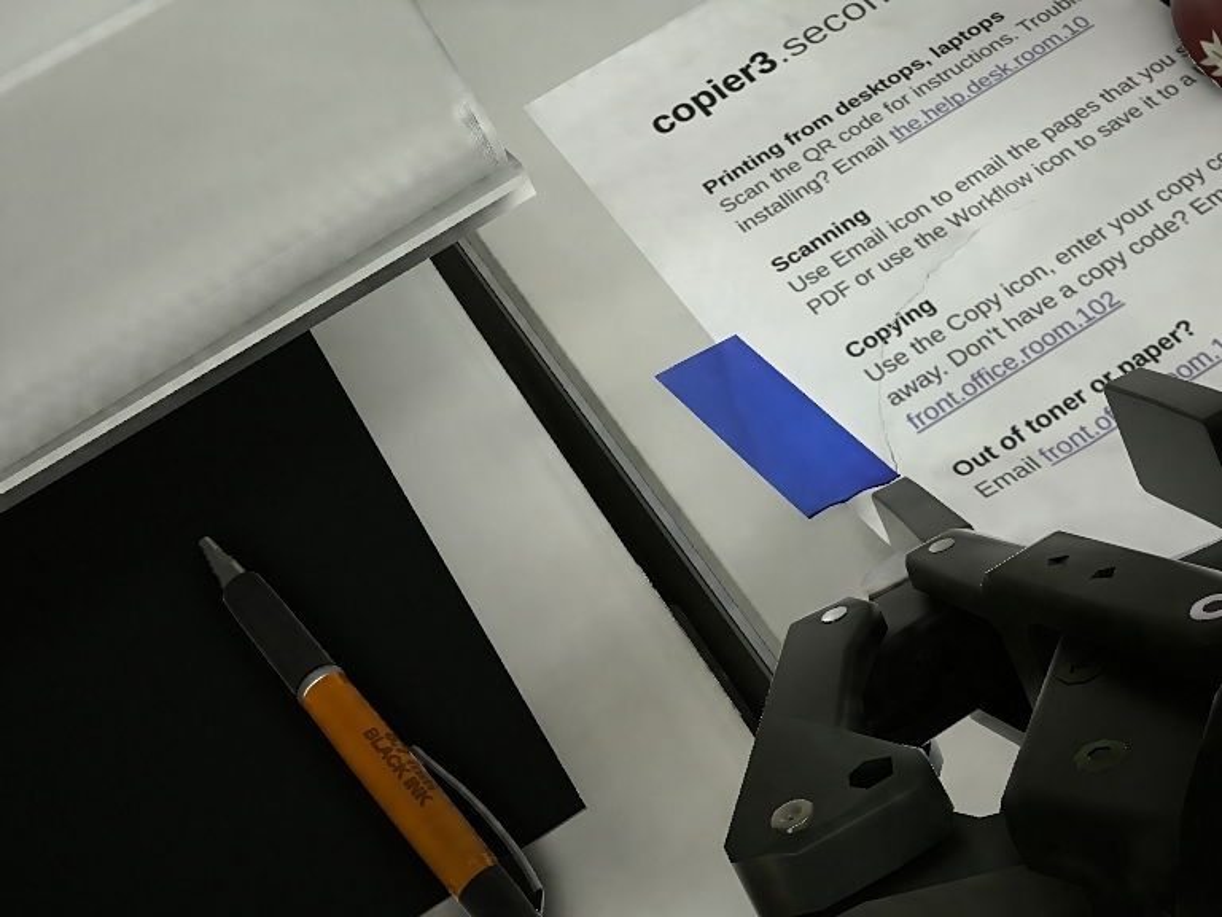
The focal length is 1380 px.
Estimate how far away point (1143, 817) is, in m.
0.124
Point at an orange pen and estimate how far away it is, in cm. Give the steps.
Location: (298, 663)
Edge pixels: (319, 727), (361, 694)
Size in pixels = √((361 − 319)² + (727 − 694)²) = 53 px
Actual size ≈ 1.2 cm
Distance = focal length × actual size ÷ size in pixels = 1380 × 1.2 ÷ 53 = 31.2 cm
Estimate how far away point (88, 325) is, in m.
0.119
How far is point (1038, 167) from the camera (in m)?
0.373
